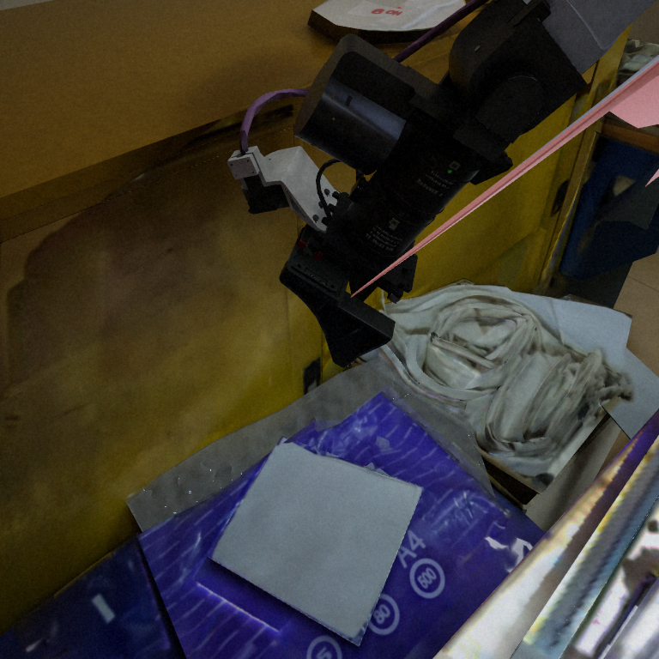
Pixel <58, 302> — depth, in inches? Return JSON.
=> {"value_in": 21.2}
What's the z-distance of the pale grey paper sheet @ <307, 553> from the camera, in inches? Return JSON.
=> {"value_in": 26.5}
Of pixel <184, 351> and pixel <620, 653>, is the latter farther from the camera? Return JSON.
=> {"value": false}
Depth comparison between pixel <355, 246> and pixel <27, 620>: which is farther? Return JSON.
=> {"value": "pixel <27, 620>"}
Which is further off, pixel <491, 258> or pixel <305, 630>? Return JSON.
=> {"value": "pixel <491, 258>"}
Any idea how far pixel <355, 246> is from the pale grey paper sheet @ <307, 553>, in inches? Return JSON.
=> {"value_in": 15.3}
